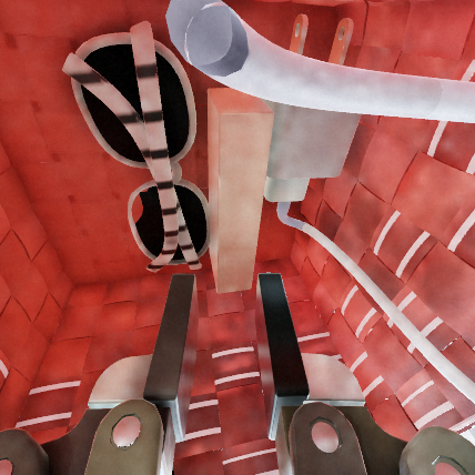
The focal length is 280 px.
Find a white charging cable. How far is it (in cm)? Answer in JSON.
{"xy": [303, 81], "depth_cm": 2.0}
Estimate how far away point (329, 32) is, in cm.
8.8
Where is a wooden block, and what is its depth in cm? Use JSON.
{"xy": [239, 180], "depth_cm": 8.5}
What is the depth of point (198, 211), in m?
0.118
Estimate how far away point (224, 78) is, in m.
0.017
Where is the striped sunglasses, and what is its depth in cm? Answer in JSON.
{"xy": [129, 122], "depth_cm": 7.8}
